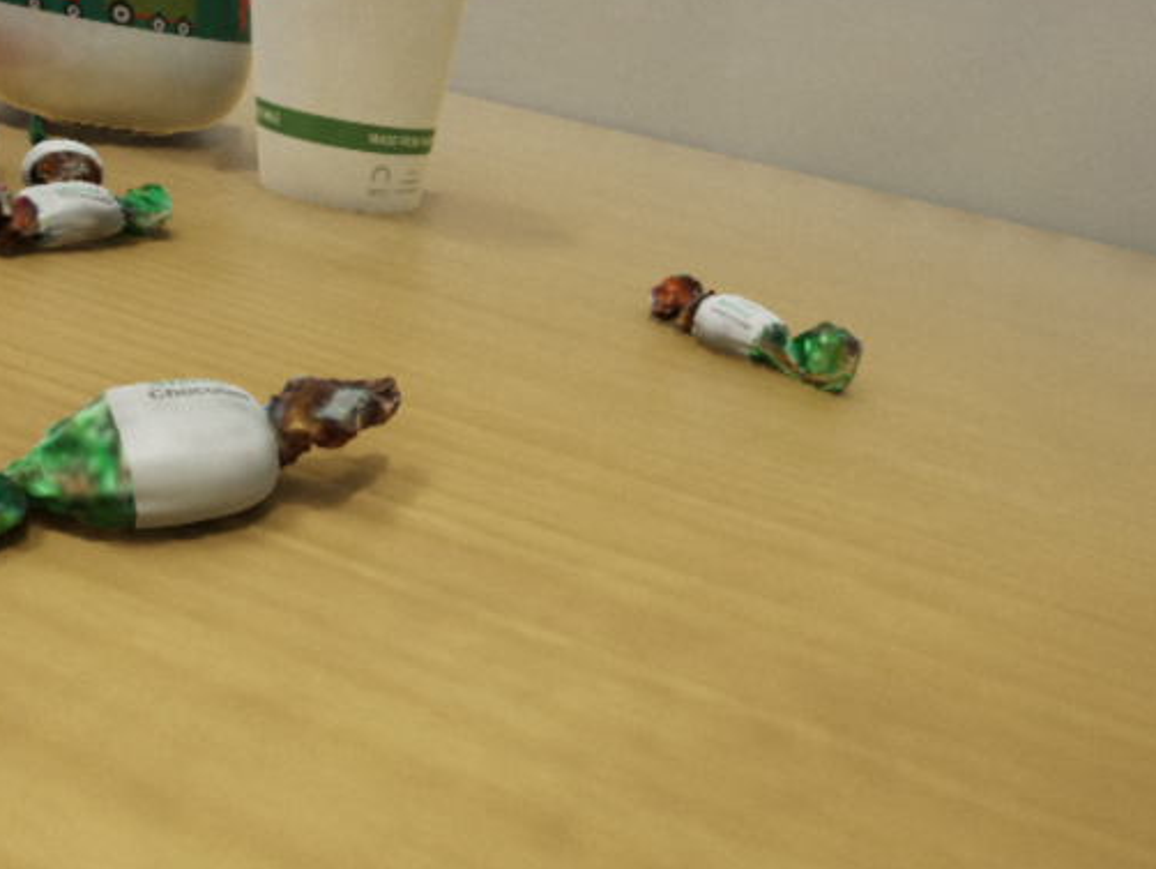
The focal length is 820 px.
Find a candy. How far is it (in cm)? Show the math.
Position in the image: (208, 434)
Endpoints: (150, 382), (166, 525)
Size in the image = √((166 - 150)² + (525 - 382)²) = 144 px
Actual size ≈ 2.0 cm
Depth = focal length · actual size / size in the image = 820 · 2.0 / 144 = 11.4 cm
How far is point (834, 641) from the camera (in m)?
0.117
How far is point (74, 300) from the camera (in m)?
0.176
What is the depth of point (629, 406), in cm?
18.2
